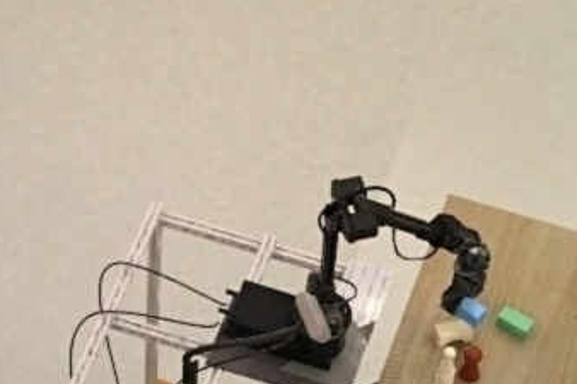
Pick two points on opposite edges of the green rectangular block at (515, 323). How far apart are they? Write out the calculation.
Real size ≈ 6.3 cm
Endpoints: (498, 314), (531, 332)
Apparent size = √((531 − 498)² + (332 − 314)²) = 38 px
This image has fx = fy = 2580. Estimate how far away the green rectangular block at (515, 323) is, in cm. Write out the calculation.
Depth = focal length × real size / apparent size = 2580 × 6.3 / 38 = 427.7 cm
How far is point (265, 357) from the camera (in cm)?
433.6
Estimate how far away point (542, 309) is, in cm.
441.1
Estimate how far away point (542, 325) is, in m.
4.391
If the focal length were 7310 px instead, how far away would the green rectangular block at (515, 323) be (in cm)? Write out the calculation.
Depth = focal length × real size / apparent size = 7310 × 6.3 / 38 = 1211.9 cm
